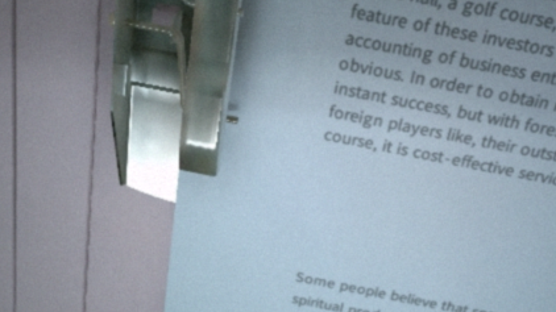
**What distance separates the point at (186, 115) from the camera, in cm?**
13.5 centimeters

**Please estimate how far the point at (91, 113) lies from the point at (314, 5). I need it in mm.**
57 millimeters

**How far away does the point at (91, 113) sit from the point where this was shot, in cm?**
15.9 centimeters

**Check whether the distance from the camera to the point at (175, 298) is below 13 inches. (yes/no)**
yes

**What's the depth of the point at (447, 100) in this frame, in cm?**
14.6 centimeters

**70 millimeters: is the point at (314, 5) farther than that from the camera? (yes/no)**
yes

